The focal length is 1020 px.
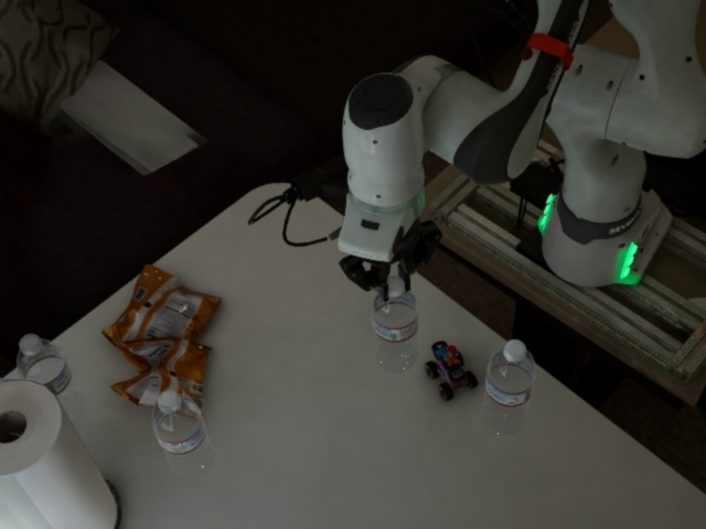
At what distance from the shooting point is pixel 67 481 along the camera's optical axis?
120.2 centimetres

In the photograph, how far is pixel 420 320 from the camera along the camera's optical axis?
1.564m

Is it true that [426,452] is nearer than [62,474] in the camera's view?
No

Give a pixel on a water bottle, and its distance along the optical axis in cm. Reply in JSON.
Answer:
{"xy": [515, 382], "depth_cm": 131.7}

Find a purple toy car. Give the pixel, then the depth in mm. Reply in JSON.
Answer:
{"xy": [456, 369], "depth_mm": 1459}

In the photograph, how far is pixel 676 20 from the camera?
125.4 centimetres

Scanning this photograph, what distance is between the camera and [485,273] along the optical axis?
172.3cm

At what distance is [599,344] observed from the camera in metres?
1.595

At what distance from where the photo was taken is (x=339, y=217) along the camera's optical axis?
5.539 ft

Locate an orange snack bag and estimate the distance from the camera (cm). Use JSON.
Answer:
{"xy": [161, 364], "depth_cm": 148.3}

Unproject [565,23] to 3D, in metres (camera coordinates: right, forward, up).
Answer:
(0.224, 1.079, 0.254)

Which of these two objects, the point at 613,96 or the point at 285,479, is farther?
the point at 285,479

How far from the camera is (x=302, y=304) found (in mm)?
1589

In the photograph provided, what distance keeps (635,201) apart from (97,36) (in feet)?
4.570

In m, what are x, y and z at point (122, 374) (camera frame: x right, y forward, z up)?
(-0.345, 1.526, -0.165)

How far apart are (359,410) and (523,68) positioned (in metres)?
0.597

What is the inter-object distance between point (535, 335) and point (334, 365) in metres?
0.426

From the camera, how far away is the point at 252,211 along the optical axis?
1704 millimetres

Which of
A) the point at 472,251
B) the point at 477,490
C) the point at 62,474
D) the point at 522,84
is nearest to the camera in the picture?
the point at 522,84

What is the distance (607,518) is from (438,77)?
2.125 ft
